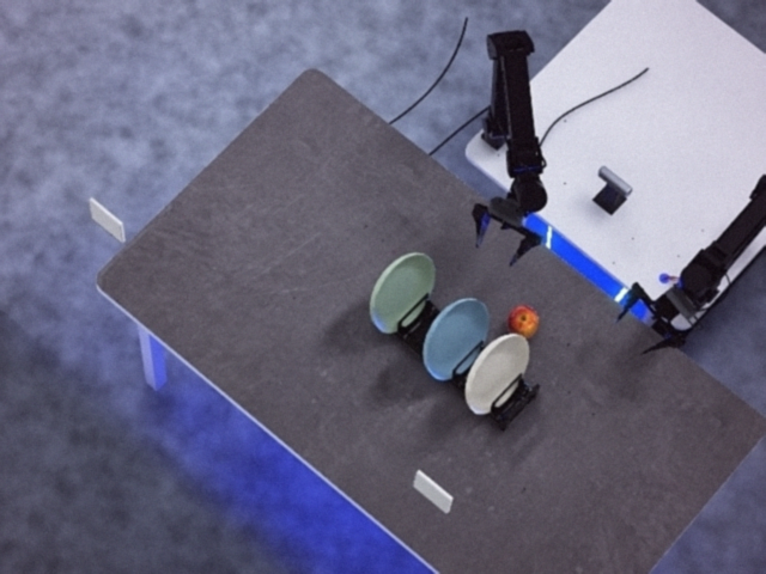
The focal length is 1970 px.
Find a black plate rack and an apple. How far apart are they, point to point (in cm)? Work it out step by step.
Black plate rack: at (429, 313), depth ~ 447.9 cm
Apple: at (520, 322), depth ~ 444.4 cm
Difference in the image plane ~ 20.5 cm
Depth difference = 447.9 - 444.4 = 3.5 cm
Total distance = sqrt(difference in the image plane**2 + depth difference**2) = sqrt(20.5**2 + 3.5**2) = 20.8 cm
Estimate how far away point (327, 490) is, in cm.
511.7
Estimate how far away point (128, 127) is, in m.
5.499
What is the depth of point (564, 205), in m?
4.636
